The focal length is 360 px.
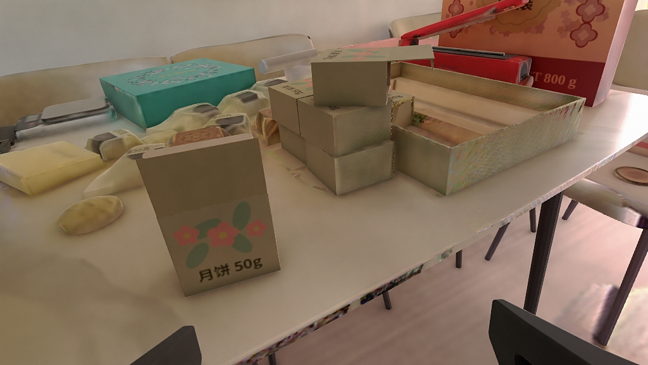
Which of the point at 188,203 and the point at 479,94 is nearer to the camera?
the point at 188,203

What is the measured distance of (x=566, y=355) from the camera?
72 mm

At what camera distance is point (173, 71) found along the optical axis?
2.729ft

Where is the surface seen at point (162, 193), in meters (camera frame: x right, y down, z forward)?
(-0.119, 0.008, 0.264)

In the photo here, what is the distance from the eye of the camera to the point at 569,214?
60.14 inches

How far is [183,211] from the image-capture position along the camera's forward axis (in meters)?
0.28

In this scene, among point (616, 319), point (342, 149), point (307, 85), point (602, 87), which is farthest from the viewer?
point (616, 319)

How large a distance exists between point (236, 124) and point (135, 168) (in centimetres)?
17.9

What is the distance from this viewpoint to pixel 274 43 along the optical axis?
116.3cm

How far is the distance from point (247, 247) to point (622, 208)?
1010mm

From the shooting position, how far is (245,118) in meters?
0.63

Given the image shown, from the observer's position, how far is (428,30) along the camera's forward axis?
2.645ft

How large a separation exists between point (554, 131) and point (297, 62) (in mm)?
580

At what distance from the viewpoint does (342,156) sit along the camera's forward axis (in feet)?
1.39

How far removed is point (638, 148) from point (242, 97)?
3.946 ft

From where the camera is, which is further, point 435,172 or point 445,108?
point 445,108

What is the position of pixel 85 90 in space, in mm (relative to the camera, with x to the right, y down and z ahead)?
(-641, -248, 958)

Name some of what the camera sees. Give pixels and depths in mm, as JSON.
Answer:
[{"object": "gift box tray", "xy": [512, 122], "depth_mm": 575}, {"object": "small floral box", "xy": [188, 187], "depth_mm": 269}]
